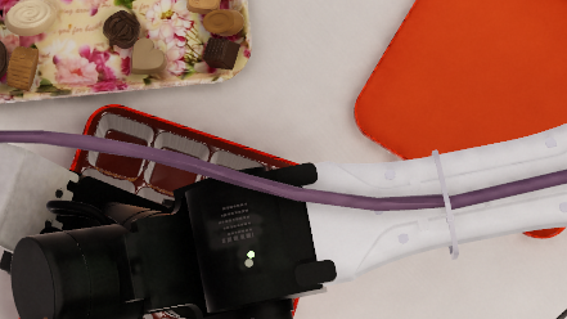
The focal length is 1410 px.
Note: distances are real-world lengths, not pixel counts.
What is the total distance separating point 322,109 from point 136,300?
35.6cm

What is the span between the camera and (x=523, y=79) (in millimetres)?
1108

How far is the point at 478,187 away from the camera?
0.728 m

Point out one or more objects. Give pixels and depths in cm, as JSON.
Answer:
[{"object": "beige heart chocolate", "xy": [151, 58], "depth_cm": 106.3}, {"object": "dark ribbed chocolate", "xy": [223, 50], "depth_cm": 106.0}, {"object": "white swirl chocolate", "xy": [40, 19], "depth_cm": 105.9}, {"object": "dark crown chocolate", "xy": [122, 32], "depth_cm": 106.7}, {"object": "small oval caramel chocolate", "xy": [229, 27], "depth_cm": 106.1}]

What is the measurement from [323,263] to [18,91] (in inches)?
16.05

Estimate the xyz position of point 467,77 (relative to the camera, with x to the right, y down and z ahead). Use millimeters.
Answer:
(144, -64, 1104)

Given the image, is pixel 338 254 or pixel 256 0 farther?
pixel 256 0

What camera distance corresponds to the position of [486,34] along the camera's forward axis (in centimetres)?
111.1

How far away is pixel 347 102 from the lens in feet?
3.584

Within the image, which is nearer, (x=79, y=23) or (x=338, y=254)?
(x=338, y=254)

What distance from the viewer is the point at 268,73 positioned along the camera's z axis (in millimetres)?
1089

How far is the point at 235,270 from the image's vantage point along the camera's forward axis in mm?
734

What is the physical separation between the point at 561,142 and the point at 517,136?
374mm

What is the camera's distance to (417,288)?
107.7cm

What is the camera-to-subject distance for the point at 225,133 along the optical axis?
3.541 ft

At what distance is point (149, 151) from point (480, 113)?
46.1 centimetres

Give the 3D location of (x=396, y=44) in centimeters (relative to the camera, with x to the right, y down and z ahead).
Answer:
(8.8, -9.0, 110.2)
